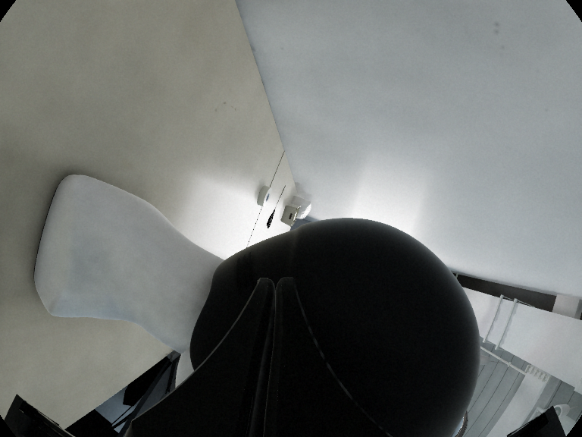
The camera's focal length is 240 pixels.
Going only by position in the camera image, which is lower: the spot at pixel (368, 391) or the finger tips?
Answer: the spot at pixel (368, 391)
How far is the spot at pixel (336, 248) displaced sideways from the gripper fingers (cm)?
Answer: 3.0 right
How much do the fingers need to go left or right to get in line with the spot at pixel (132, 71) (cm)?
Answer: 15.2 left
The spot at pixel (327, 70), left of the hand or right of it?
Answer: right
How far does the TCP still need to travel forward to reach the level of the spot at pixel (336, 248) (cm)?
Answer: 3.8
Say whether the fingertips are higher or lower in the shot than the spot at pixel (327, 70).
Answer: lower
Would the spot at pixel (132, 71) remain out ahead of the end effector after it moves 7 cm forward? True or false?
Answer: true
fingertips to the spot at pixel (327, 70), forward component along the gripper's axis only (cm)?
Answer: 38.1
